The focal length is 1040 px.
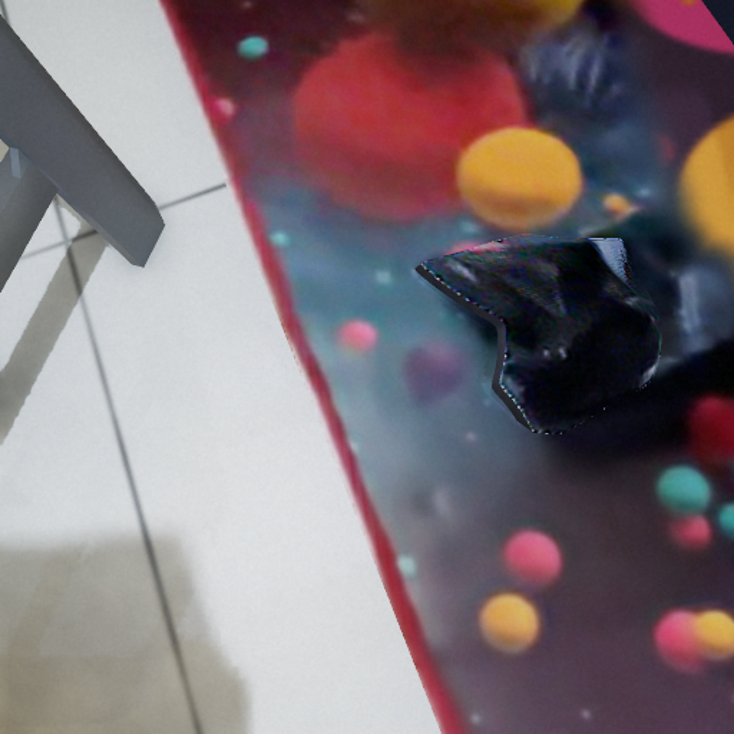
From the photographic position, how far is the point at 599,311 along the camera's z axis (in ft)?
1.813

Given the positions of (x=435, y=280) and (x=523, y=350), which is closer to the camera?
(x=523, y=350)

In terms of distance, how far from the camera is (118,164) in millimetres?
630

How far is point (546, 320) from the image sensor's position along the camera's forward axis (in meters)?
0.560

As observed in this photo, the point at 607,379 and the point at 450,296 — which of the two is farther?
the point at 450,296

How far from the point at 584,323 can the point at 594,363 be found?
0.072 ft

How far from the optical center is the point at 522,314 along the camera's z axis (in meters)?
0.569

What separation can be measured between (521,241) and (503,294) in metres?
0.046

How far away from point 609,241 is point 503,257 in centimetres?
7.4

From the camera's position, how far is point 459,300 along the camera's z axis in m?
0.606

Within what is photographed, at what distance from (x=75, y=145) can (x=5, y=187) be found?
51 millimetres

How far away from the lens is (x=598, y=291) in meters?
0.565

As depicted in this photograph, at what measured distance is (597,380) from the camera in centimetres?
56.0

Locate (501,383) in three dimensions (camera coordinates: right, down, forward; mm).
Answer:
(72, 9, 561)

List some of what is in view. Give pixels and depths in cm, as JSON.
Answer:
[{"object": "glossy black bag", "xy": [556, 336], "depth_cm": 55.2}]

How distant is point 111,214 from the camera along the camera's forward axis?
622 millimetres

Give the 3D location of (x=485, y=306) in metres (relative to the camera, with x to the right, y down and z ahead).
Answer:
(0.067, -0.034, 0.588)
